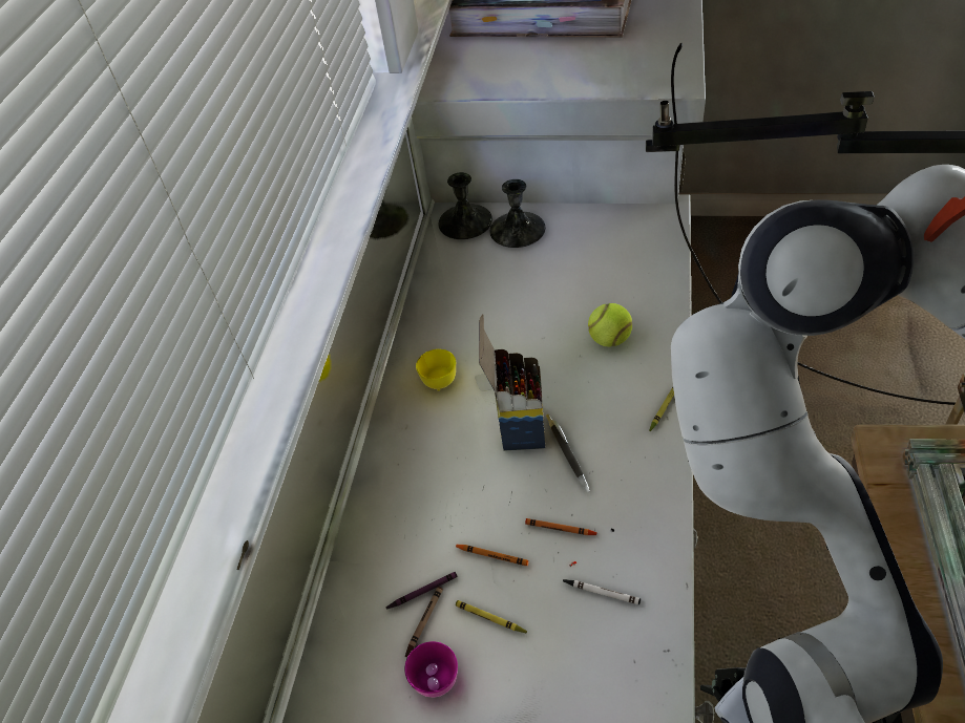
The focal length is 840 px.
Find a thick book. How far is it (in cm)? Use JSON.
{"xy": [527, 14], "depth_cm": 138.8}
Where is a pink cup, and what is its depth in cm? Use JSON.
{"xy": [418, 664], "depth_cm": 94.6}
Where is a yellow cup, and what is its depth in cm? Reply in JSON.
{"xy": [443, 369], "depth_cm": 123.3}
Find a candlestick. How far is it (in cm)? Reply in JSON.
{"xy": [525, 231], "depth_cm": 139.8}
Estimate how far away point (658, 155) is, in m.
1.35
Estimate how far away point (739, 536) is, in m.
1.97
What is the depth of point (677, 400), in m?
0.76
